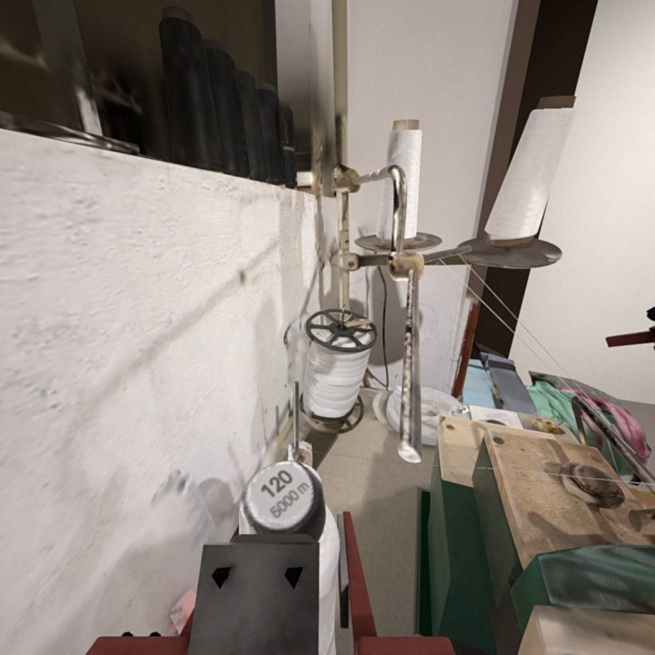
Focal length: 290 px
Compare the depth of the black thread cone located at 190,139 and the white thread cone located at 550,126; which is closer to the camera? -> black thread cone
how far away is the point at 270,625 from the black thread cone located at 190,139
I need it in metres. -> 0.326
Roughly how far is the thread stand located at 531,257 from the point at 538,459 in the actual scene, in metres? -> 0.325
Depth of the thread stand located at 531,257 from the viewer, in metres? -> 0.445
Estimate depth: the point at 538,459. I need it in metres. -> 0.244
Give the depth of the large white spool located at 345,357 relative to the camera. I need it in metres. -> 0.429
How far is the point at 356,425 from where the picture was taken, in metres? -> 0.514
